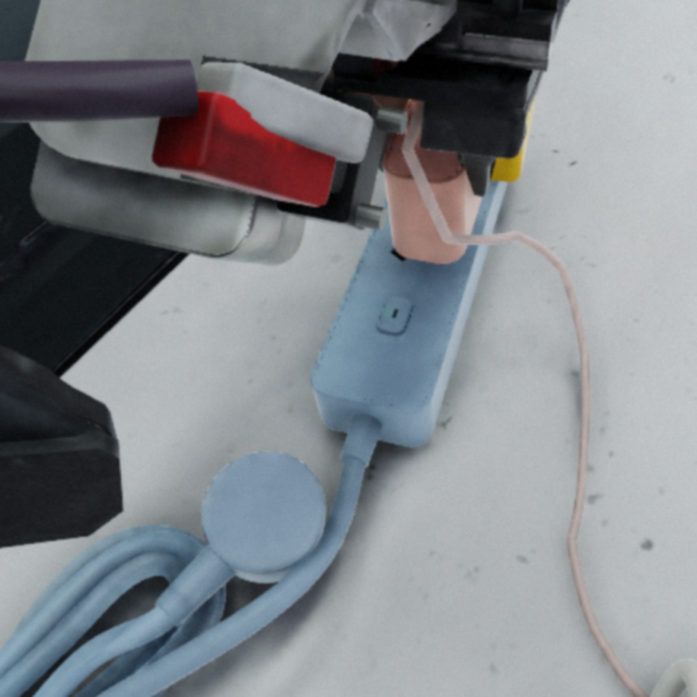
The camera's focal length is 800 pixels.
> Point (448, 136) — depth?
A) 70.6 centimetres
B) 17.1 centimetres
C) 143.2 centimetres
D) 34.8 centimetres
B) 17.1 centimetres
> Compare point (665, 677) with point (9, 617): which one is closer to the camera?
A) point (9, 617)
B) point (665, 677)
B) point (665, 677)
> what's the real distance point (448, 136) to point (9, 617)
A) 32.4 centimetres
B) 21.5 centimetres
B) 21.5 centimetres
